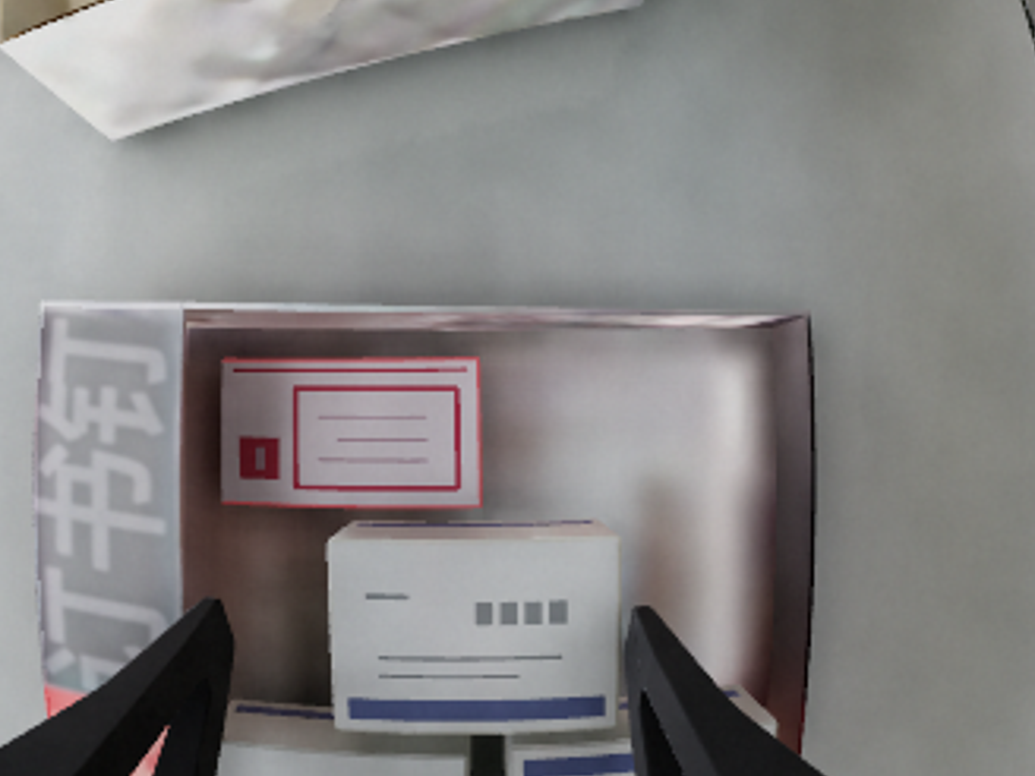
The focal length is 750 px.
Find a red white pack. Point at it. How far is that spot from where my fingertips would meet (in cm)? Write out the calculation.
Where the fingertips would meet: pixel (424, 631), depth: about 12.3 cm
Red white pack: pixel (342, 421), depth: about 14.6 cm
Forward = object depth - fingertip depth = 14.6 - 12.3 = 2.3 cm
Right of the fingertips: about -1.7 cm
Down from the fingertips: about -3.5 cm
Distance = sqrt(forward^2 + right^2 + down^2) = sqrt(2.3^2 + (-1.7)^2 + (-3.5)^2) = 4.5 cm
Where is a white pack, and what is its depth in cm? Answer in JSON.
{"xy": [512, 619], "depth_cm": 12.7}
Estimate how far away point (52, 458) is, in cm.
12.8
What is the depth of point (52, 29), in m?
0.121
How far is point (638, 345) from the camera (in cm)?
16.1
